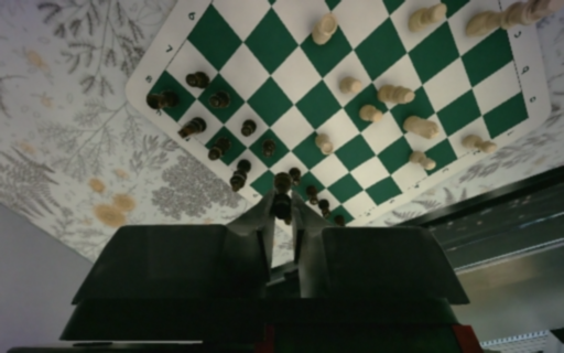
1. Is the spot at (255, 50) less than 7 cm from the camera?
no
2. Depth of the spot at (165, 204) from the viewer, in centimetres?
The spot at (165, 204) sits about 26.6 cm away.
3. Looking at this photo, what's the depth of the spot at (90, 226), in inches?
It's 11.3 in away.
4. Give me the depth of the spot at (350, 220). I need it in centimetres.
Close to 27.6 cm.
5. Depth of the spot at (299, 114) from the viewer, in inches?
Maybe 7.9 in.
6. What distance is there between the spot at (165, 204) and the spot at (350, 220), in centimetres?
27.8 cm or so.
